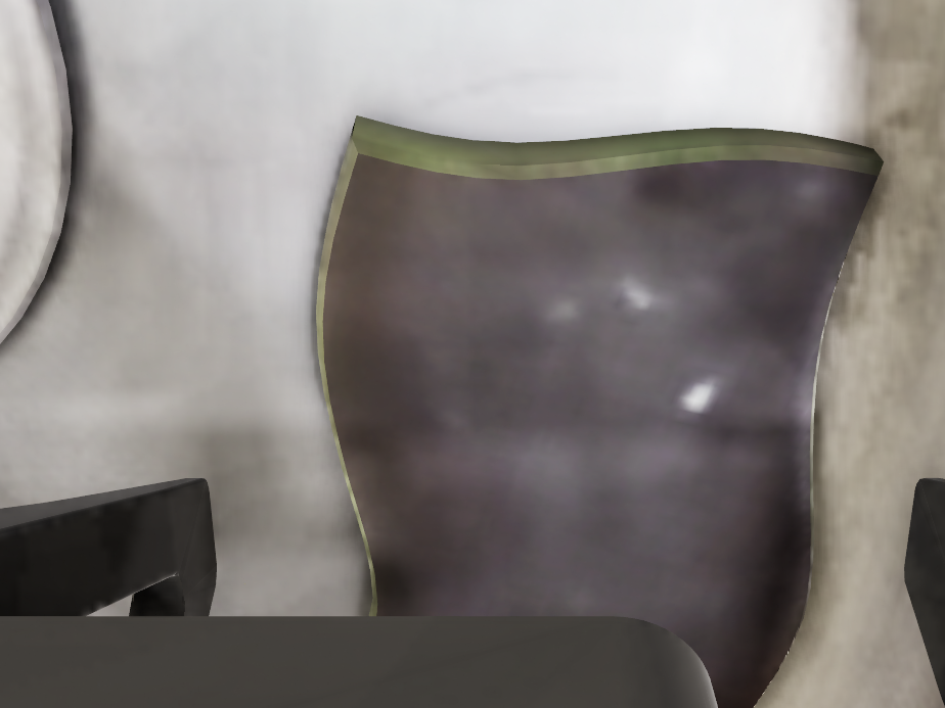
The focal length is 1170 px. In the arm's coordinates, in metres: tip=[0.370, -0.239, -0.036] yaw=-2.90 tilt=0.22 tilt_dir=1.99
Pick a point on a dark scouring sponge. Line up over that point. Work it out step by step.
Dark scouring sponge: pixel (671, 370)
Where the gripper would land: (547, 412)
Offset right in the picture: about 0.017 m
Offset up in the picture: about 0.007 m
Picture right, in the arm's axes = (cos(yaw), sin(yaw)) = (cos(-2.90), sin(-2.90)) = (-0.971, -0.239)
Picture up, in the arm's axes = (-sin(yaw), cos(yaw)) = (0.239, -0.971)
Move = offset right * picture right + offset up * picture up = 0.017 * (-0.971, -0.239) + 0.007 * (0.239, -0.971) = (-0.015, -0.011) m
New position = tip + move = (0.370, -0.239) + (-0.015, -0.011) = (0.355, -0.250) m
Distance to move = sqrt((-0.015)^2 + (-0.011)^2) = 0.019 m
Lined up before the move (within 0.02 m)? 0.019 < 0.02, so yes
